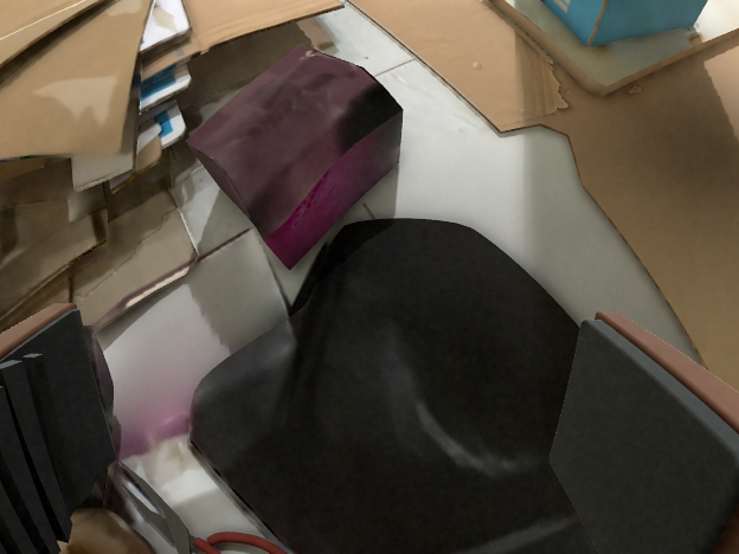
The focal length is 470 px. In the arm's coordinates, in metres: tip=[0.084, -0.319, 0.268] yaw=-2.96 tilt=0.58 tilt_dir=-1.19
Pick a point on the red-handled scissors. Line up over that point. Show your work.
Red-handled scissors: pixel (178, 527)
Where the gripper would land: (390, 417)
Error right in the image ≈ -0.171 m
Error up in the image ≈ -0.098 m
Image right, in the arm's axes = (cos(yaw), sin(yaw)) = (cos(-2.96), sin(-2.96)) = (-0.984, -0.181)
Image up, in the arm's axes = (-sin(yaw), cos(yaw)) = (0.181, -0.984)
Move = error right × image right + error up × image up = -0.171 × (-0.984, -0.181) + (-0.098) × (0.181, -0.984) = (0.151, 0.127) m
Goal = tip + move = (0.084, -0.319) + (0.151, 0.127) = (0.235, -0.192) m
Length of the move = √(0.151² + 0.127²) = 0.197 m
Lined up to begin with (within 0.02 m)? 0.197 ≥ 0.02, so no
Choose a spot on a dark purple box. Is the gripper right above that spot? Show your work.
Dark purple box: pixel (294, 184)
Where the gripper would land: (390, 417)
Error right in the image ≈ -0.064 m
Error up in the image ≈ 0.158 m
Image right, in the arm's axes = (cos(yaw), sin(yaw)) = (cos(-2.96), sin(-2.96)) = (-0.984, -0.181)
Image up, in the arm's axes = (-sin(yaw), cos(yaw)) = (0.181, -0.984)
Move = error right × image right + error up × image up = -0.064 × (-0.984, -0.181) + 0.158 × (0.181, -0.984) = (0.092, -0.144) m
Goal = tip + move = (0.084, -0.319) + (0.092, -0.144) = (0.176, -0.463) m
Length of the move = √(0.092² + (-0.144)²) = 0.171 m
Lined up (within 0.02 m)? 0.171 ≥ 0.02, so no
